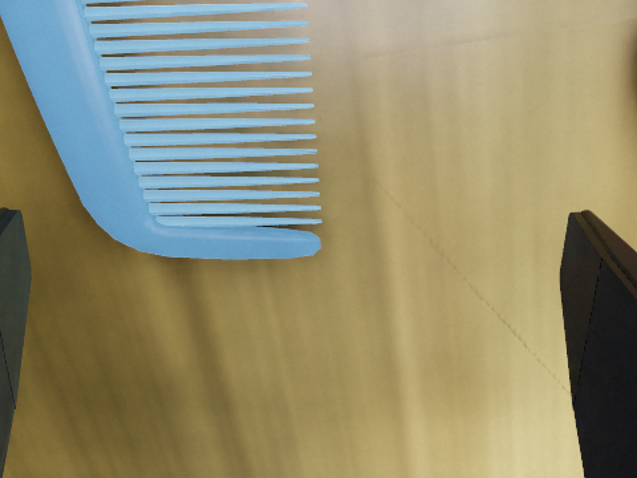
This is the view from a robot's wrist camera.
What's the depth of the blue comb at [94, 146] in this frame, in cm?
The depth is 14.4 centimetres.
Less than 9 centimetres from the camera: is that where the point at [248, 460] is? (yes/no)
No
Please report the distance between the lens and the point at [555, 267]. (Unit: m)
The point at [555, 267] sits about 0.165 metres away.
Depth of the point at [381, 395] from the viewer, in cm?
18.2 centimetres or so.
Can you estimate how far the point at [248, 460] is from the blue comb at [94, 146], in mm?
Around 88 millimetres.
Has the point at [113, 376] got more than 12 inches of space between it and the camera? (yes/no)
No
